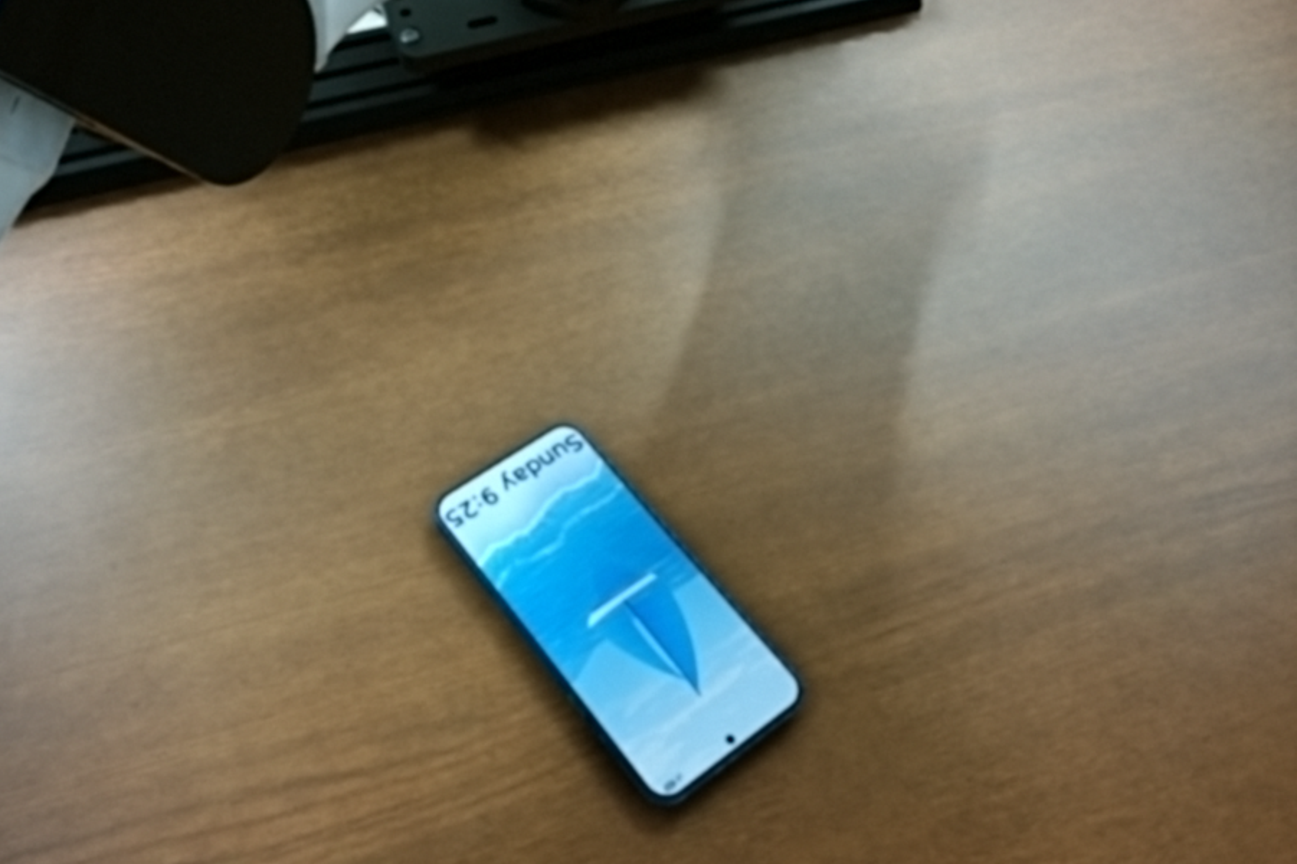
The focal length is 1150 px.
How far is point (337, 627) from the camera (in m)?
0.467
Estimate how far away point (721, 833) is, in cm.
42.6
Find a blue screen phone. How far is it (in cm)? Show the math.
Pixel: (543, 542)
Opposite edges: (504, 456), (737, 757)
Apparent size = √((737 - 504)² + (757 - 456)²) = 381 px
True size ≈ 15.8 cm
Distance from the camera = focal length × true size / apparent size = 1150 × 15.8 / 381 = 47.7 cm
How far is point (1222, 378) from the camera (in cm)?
53.1
